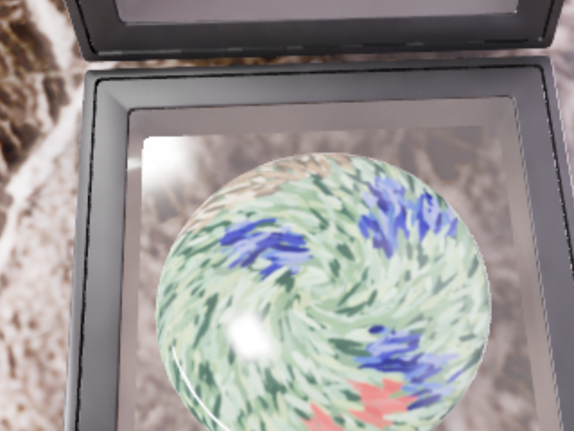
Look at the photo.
- Depth estimate for the point at (x=133, y=56), please.
- around 115mm
- Work out how far the point at (x=167, y=367) is from the camera's viewpoint.
- around 100mm
- From where this photo was taken, how far away is the point at (x=350, y=395)?
- around 94mm
- Give the depth of the point at (x=180, y=51) relative to the camera.
- around 114mm
- Given the point at (x=81, y=395) and the point at (x=45, y=257), return the one closer to the camera.
- the point at (x=81, y=395)
- Distance of the point at (x=282, y=404) from the lens?
- around 94mm
